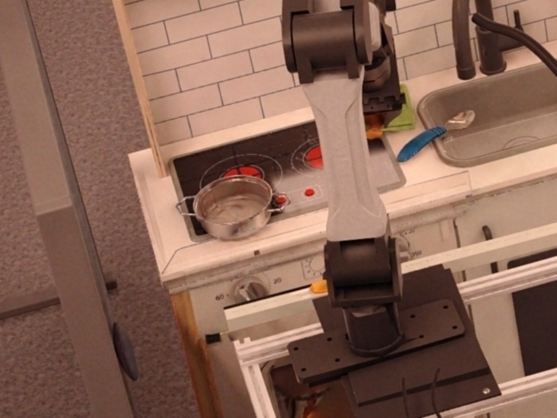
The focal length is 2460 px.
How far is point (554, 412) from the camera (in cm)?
329.9
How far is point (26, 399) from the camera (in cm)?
388.7
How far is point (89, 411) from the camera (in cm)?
383.6
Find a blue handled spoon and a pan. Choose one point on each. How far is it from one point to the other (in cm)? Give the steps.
Blue handled spoon: at (430, 133), depth ≈ 314.3 cm
Pan: at (241, 195), depth ≈ 311.5 cm
Difference in the image plane ≈ 25.4 cm
Depth difference = 314.3 - 311.5 = 2.8 cm
Distance = √(difference in the image plane² + depth difference²) = √(25.4² + 2.8²) = 25.6 cm
